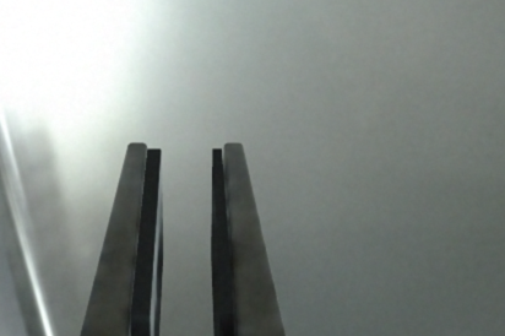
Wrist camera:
For alignment with pixel column 418, row 200, the direction of travel is right.
The forward offset of pixel column 418, row 200 from the gripper's fingertips along the gripper's pointing direction is 117 mm.
